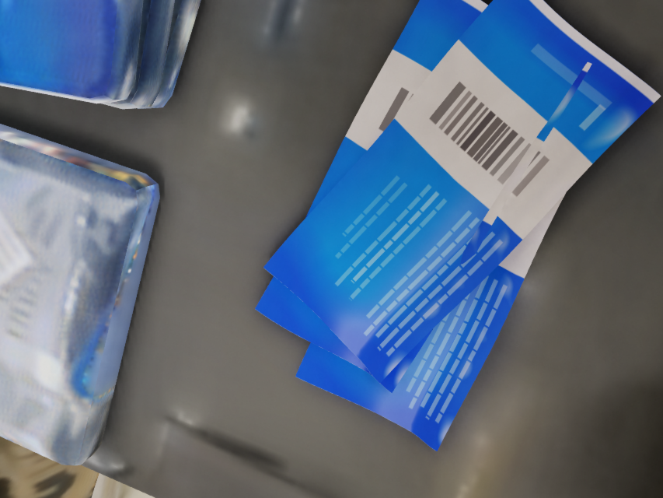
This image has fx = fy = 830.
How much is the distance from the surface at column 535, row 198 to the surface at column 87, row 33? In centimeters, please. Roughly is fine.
I get 14cm.
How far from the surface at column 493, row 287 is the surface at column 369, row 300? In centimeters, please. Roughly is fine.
It comes to 4cm.
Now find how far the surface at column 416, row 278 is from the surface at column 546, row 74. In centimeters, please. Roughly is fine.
~8cm
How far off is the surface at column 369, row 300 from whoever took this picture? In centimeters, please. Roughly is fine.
Roughly 28cm from the viewpoint.
